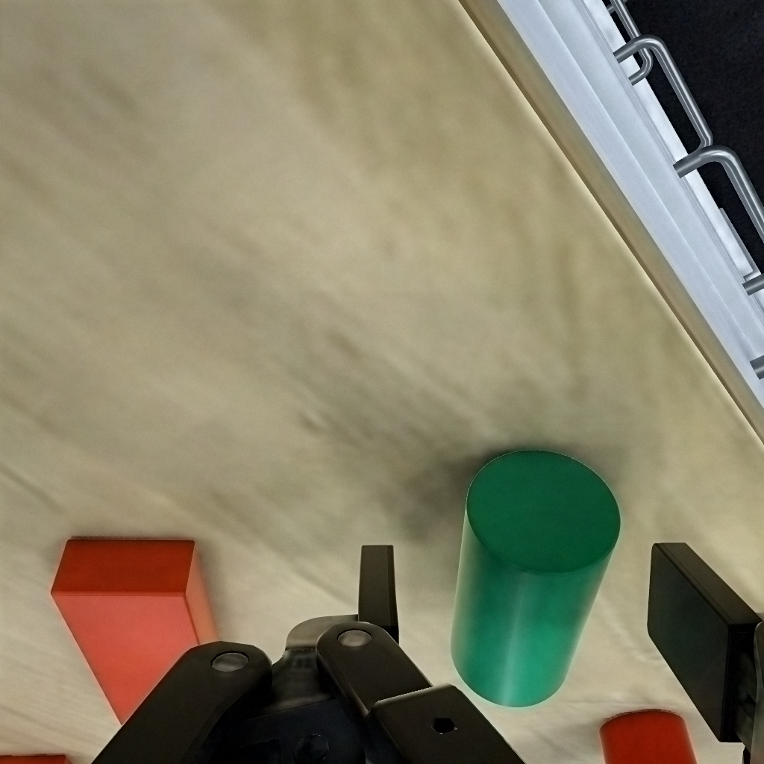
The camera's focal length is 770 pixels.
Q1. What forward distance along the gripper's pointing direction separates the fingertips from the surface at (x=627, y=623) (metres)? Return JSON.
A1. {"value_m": 0.039}

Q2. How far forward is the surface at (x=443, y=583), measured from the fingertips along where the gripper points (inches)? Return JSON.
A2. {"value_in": 1.0}

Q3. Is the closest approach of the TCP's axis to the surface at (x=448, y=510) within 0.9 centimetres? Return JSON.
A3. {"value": false}

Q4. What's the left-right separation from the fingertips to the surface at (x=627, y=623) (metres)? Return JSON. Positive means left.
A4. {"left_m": -0.039}

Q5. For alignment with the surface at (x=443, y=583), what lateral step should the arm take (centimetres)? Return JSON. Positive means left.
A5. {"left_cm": 1.4}

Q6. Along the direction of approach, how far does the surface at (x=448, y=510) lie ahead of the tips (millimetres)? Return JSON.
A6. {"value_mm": 8}

